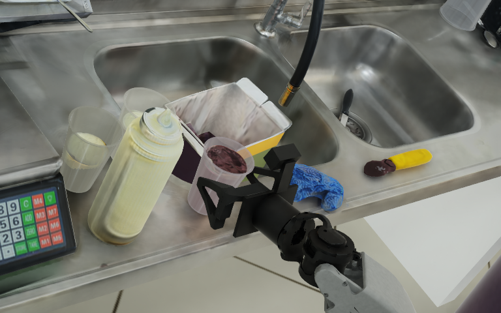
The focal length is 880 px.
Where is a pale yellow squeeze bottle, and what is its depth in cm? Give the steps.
Pixel: (144, 182)
Edge pixels: (107, 171), (159, 195)
Size in pixels = √((159 - 107)² + (195 - 171)²) = 57 px
Real size ≈ 7.5 cm
Depth = focal length · real size / size in pixels = 880 · 7.5 / 57 = 115.8 cm
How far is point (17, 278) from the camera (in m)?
1.098
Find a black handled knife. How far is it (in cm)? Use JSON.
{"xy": [346, 111], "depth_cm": 192.3}
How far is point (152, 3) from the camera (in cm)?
163.2
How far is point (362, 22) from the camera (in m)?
1.995
